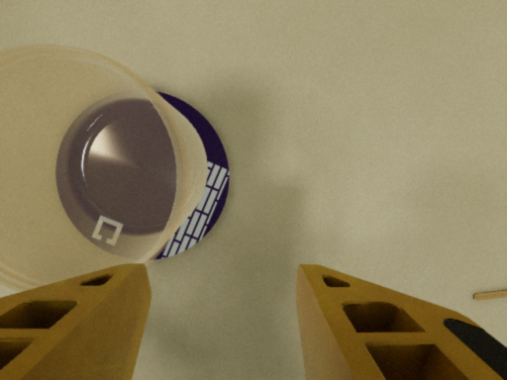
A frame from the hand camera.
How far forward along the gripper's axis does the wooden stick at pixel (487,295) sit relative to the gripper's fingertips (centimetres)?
About 10.9 centimetres, forward only.
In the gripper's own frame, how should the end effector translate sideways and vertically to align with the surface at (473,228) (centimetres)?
The gripper should go 17.5 centimetres to the right and 8.2 centimetres down.
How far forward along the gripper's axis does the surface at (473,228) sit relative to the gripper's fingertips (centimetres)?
About 13.2 centimetres, forward only.
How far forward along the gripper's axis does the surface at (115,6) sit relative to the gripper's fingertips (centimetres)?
About 18.4 centimetres, forward only.
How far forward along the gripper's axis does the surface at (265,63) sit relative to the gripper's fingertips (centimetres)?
About 17.4 centimetres, forward only.
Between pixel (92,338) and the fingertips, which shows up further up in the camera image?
In the camera image, the fingertips appear further up.
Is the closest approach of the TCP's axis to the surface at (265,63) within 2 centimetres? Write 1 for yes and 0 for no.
0
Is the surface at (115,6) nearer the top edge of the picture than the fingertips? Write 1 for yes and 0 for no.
1.
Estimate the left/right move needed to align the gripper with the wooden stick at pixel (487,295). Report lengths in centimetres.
18.8 centimetres to the right, approximately.
